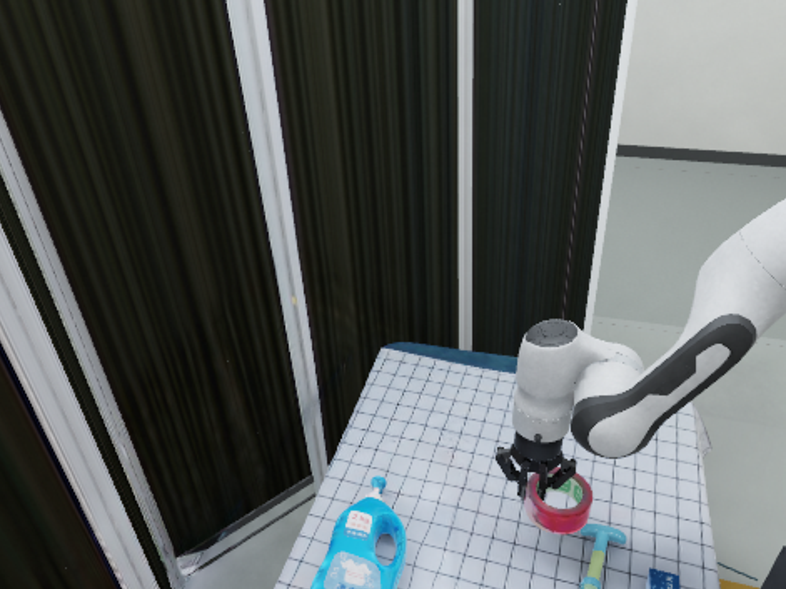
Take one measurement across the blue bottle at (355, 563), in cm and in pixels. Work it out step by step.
Real size ~ 13.1 cm
Edges: (325, 554), (400, 578)
Size in pixels = sqrt((400 - 325)**2 + (578 - 554)**2) = 79 px
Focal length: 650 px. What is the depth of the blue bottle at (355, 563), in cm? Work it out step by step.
Depth = focal length * real size / size in pixels = 650 * 13.1 / 79 = 107.8 cm
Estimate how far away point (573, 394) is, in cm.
93.7
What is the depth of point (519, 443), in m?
1.007
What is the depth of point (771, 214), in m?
0.739
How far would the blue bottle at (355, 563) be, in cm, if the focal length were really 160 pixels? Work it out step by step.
Depth = focal length * real size / size in pixels = 160 * 13.1 / 79 = 26.5 cm
